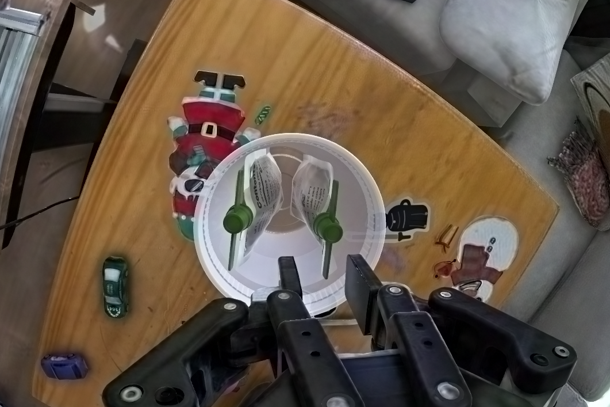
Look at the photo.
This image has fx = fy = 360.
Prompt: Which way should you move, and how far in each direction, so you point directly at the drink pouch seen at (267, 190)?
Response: left 20mm and up 18mm

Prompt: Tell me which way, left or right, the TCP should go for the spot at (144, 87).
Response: left

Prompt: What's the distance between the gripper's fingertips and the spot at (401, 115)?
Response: 233mm

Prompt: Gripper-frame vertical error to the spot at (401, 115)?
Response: up 80mm

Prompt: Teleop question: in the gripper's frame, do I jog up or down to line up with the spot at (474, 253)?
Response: down

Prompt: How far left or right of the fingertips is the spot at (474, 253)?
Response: right 220mm

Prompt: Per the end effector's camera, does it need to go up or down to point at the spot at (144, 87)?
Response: up

